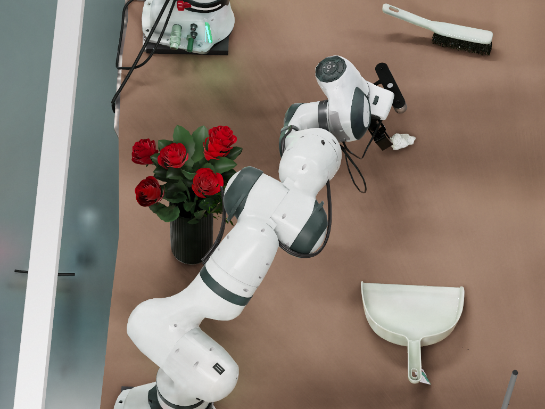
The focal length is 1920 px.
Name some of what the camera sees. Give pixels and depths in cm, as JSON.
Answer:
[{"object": "dustpan", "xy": [406, 308], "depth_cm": 423.8}, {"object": "white brush", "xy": [485, 44], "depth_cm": 458.2}, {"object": "white crumpled paper", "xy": [398, 144], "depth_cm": 443.3}]

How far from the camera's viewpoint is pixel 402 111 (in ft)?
13.77

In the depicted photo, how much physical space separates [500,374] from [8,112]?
1.83 metres

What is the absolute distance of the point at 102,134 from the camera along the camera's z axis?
5332 millimetres

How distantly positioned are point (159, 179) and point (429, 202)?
700 mm

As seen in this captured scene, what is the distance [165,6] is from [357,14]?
49.5 cm

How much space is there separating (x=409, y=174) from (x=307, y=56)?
40.4 centimetres

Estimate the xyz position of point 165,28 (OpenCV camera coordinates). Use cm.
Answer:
(-25.3, -41.8, 454.9)

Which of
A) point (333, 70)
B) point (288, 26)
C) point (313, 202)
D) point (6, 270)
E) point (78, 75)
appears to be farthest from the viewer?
point (78, 75)

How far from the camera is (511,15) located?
15.341 feet

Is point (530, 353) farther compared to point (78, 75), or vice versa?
point (78, 75)

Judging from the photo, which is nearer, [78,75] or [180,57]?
[180,57]

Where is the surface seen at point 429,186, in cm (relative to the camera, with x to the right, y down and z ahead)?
(36.2, -4.1, 441.0)

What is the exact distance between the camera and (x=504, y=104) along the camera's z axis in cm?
453.6

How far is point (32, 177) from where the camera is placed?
5.25 metres

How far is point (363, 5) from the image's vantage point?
15.350ft

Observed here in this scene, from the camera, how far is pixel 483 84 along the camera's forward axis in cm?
456.4

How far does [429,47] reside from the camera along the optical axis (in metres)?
4.62
